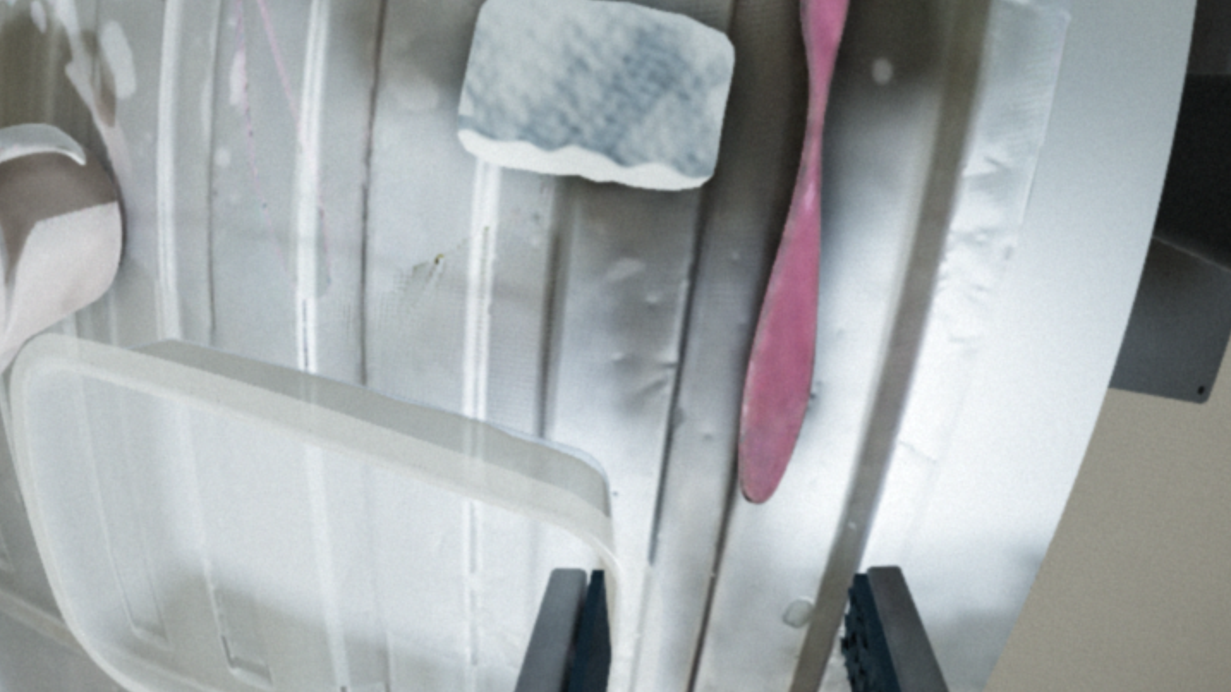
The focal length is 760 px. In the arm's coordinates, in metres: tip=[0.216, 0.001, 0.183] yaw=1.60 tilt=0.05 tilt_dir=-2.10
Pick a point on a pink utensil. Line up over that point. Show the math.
Pink utensil: at (782, 359)
Spot straight below the gripper: (730, 370)
Offset right in the image ≈ 0.014 m
Offset up in the image ≈ 0.008 m
Image right, in the arm's axes = (cos(yaw), sin(yaw)) = (cos(1.60), sin(1.60)) = (-0.029, 1.000)
Image up, in the arm's axes = (-sin(yaw), cos(yaw)) = (-1.000, -0.029)
Move = offset right × image right + offset up × image up = 0.014 × (-0.029, 1.000) + 0.008 × (-1.000, -0.029) = (-0.008, 0.014) m
New position = tip + move = (0.216, 0.001) + (-0.008, 0.014) = (0.208, 0.015) m
Distance to move = √((-0.008)² + 0.014²) = 0.016 m
Lined up already (within 0.02 m)? 0.016 < 0.02, so yes
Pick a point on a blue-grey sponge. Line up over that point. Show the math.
Blue-grey sponge: at (624, 103)
Spot straight below the gripper: (730, 370)
Offset right in the image ≈ -0.030 m
Offset up in the image ≈ 0.081 m
Image right, in the arm's axes = (cos(yaw), sin(yaw)) = (cos(1.60), sin(1.60)) = (-0.029, 1.000)
Image up, in the arm's axes = (-sin(yaw), cos(yaw)) = (-1.000, -0.029)
Move = offset right × image right + offset up × image up = -0.030 × (-0.029, 1.000) + 0.081 × (-1.000, -0.029) = (-0.080, -0.032) m
New position = tip + move = (0.216, 0.001) + (-0.080, -0.032) = (0.136, -0.031) m
Distance to move = √((-0.080)² + (-0.032)²) = 0.086 m
Lined up already (within 0.02 m)? 0.086 ≥ 0.02, so no
